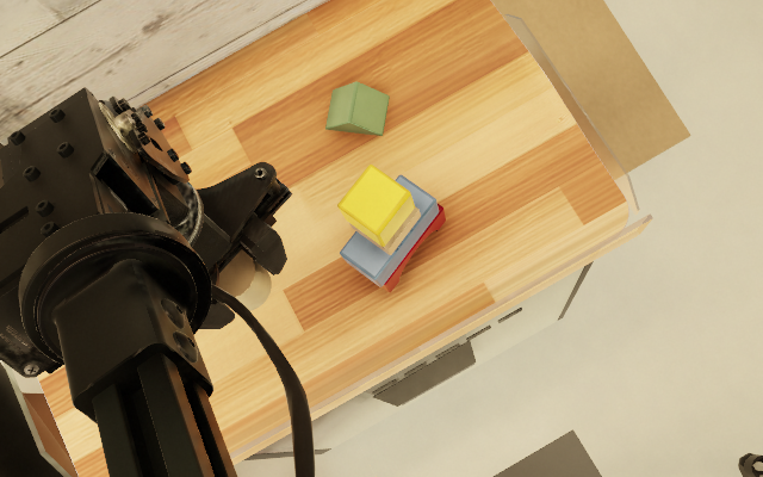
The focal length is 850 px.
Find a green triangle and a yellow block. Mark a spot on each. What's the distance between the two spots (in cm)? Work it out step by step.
Green triangle: at (357, 115), depth ≈ 55.4 cm
Yellow block: at (377, 217), depth ≈ 44.8 cm
Difference across the image ≈ 7.1 cm
Depth difference = 55.4 − 44.8 = 10.6 cm
Straight-line distance = √(difference across the image² + depth difference²) = √(7.1² + 10.6²) = 12.8 cm
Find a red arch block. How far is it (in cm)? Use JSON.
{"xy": [430, 228], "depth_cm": 52.4}
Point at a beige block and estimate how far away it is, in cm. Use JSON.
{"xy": [388, 248], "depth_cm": 47.4}
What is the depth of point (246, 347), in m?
0.547
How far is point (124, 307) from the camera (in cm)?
20.2
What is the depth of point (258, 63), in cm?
59.2
